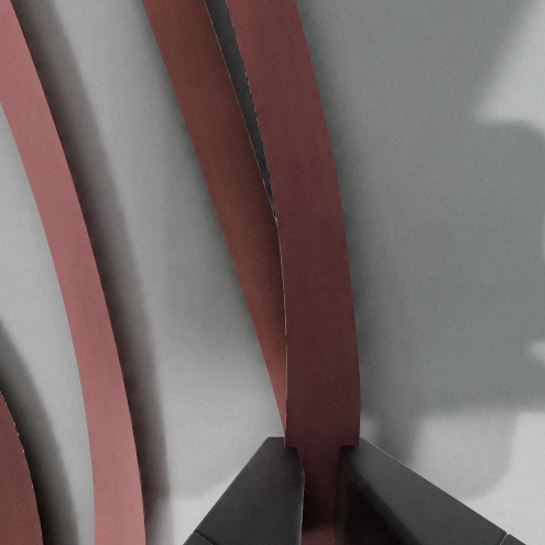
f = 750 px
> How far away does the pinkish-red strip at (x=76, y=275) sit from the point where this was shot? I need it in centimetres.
Around 10.9 centimeters.
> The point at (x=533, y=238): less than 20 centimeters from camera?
yes
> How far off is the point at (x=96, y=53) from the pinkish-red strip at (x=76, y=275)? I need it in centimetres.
roughly 3.1 centimeters
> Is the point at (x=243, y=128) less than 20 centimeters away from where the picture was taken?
yes
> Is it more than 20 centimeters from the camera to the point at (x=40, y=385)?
no
